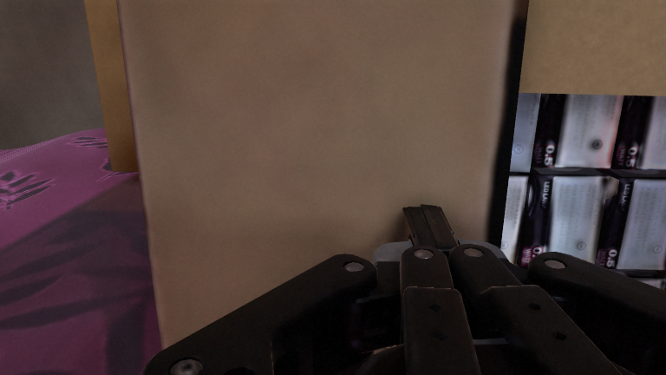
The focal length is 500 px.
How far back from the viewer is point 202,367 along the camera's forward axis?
0.285ft

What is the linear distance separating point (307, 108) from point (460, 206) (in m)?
0.06

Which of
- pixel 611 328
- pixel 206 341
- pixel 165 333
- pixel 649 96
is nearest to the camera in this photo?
pixel 206 341

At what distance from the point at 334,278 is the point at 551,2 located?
0.383 feet

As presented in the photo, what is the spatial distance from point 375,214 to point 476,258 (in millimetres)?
48

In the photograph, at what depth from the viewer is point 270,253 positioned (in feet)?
0.58

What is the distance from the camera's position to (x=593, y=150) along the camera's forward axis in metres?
0.24

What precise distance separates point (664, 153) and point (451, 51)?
6.19 inches

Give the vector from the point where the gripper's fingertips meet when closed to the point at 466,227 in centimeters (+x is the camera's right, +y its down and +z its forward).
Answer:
(1.4, -0.1, -0.9)

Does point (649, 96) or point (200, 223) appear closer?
point (200, 223)

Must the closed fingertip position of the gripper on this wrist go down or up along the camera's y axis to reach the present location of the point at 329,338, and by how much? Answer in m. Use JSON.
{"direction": "down", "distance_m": 0.024}

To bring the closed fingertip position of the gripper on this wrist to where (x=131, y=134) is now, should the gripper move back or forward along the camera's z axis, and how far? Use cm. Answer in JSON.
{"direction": "forward", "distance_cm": 50.3}

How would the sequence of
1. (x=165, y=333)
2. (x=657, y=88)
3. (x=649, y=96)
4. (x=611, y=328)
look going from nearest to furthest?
(x=611, y=328), (x=657, y=88), (x=165, y=333), (x=649, y=96)

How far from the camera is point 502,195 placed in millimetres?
159

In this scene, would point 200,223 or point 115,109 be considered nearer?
point 200,223

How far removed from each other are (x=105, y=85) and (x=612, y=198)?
0.61 metres

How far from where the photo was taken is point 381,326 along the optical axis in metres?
0.12

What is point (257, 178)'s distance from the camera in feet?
0.55

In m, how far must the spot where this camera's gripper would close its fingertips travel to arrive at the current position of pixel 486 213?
0.02

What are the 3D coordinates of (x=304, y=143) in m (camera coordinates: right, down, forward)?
(-0.009, -0.014, 0.161)

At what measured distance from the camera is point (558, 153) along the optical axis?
242 mm

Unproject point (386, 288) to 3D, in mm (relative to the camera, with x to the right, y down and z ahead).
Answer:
(13, 25, 122)

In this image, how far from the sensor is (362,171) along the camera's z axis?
0.531 ft

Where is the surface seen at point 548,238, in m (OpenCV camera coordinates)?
(0.110, 0.026, 0.256)

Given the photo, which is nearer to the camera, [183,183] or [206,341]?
[206,341]

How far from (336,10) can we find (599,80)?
93 mm

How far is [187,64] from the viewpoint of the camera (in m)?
0.16
